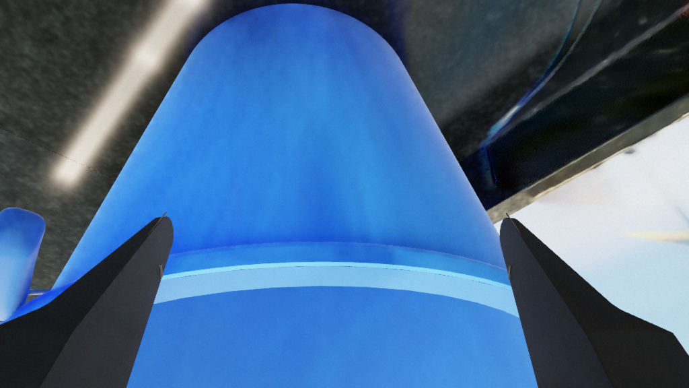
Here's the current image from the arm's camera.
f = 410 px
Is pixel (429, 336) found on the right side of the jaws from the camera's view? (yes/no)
yes
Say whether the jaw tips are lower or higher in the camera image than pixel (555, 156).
lower
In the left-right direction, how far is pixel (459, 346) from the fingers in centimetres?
right 8.5 centimetres
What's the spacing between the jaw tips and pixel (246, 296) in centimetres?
about 30.6 centimetres
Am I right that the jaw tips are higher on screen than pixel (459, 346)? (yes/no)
yes
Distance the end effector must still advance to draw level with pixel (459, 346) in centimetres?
about 9.8 centimetres
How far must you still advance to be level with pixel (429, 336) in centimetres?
about 11.7 centimetres
